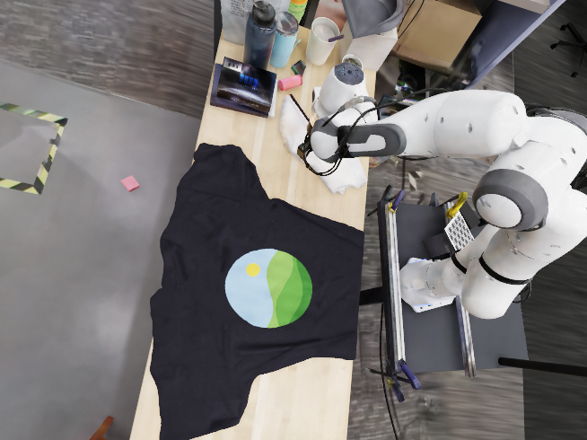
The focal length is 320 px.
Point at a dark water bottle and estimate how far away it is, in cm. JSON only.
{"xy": [261, 38], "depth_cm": 96.5}
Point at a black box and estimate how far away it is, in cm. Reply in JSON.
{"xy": [245, 76], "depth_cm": 104.2}
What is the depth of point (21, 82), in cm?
185.4
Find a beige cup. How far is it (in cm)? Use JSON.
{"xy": [316, 51], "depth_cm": 113.1}
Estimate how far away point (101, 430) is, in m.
1.483
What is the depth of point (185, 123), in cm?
207.1
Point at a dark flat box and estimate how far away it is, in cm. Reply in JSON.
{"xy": [221, 101], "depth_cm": 104.2}
